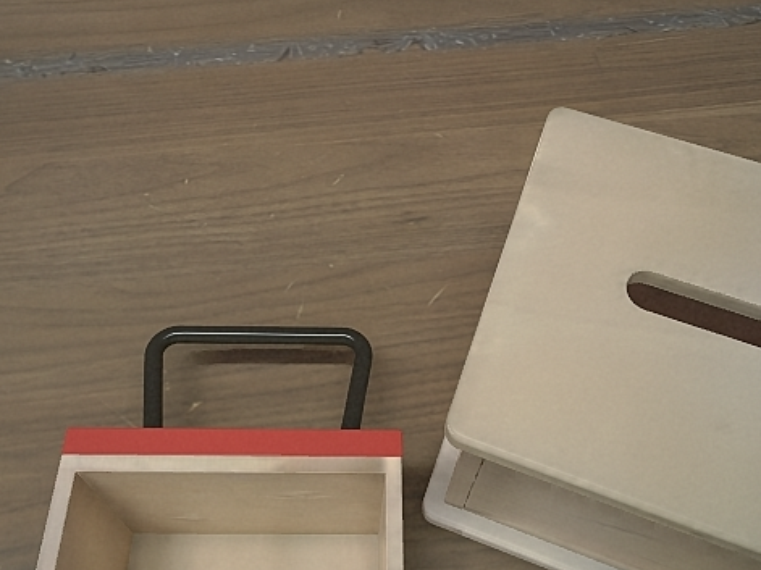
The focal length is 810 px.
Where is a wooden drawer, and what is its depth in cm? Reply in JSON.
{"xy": [265, 507], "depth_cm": 30.3}
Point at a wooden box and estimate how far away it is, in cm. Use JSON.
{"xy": [692, 414], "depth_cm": 25.9}
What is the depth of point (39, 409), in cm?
36.9
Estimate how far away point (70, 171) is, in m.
0.446
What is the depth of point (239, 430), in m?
0.275
